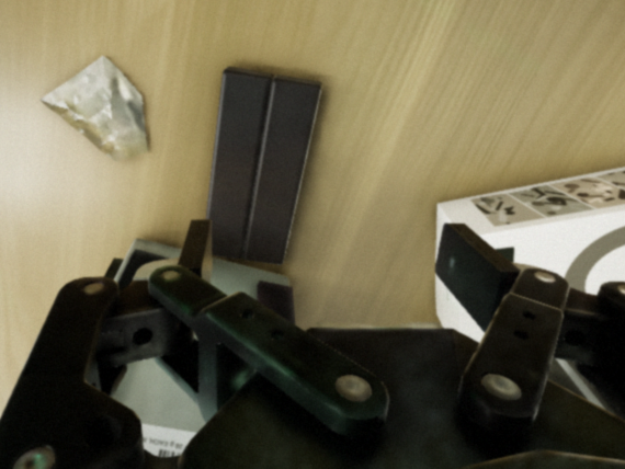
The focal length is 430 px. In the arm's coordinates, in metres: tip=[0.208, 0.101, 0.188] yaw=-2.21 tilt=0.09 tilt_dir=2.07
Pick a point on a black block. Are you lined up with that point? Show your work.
Black block: at (254, 191)
Spot straight below the gripper: (296, 129)
Gap right in the picture ~ -0.027 m
Gap up in the picture ~ -0.049 m
Picture right, in the arm's axes = (cos(yaw), sin(yaw)) = (cos(-2.21), sin(-2.21)) = (-0.597, -0.803)
Picture up, in the arm's axes = (-sin(yaw), cos(yaw)) = (0.803, -0.597)
Move = gap right * picture right + gap up * picture up = -0.027 * (-0.597, -0.803) + (-0.049) * (0.803, -0.597) = (-0.023, 0.051) m
Goal = tip + move = (0.208, 0.101) + (-0.023, 0.051) = (0.185, 0.152) m
Length of the move = sqrt((-0.023)**2 + 0.051**2) = 0.056 m
Lined up (within 0.02 m)? 0.056 >= 0.02, so no
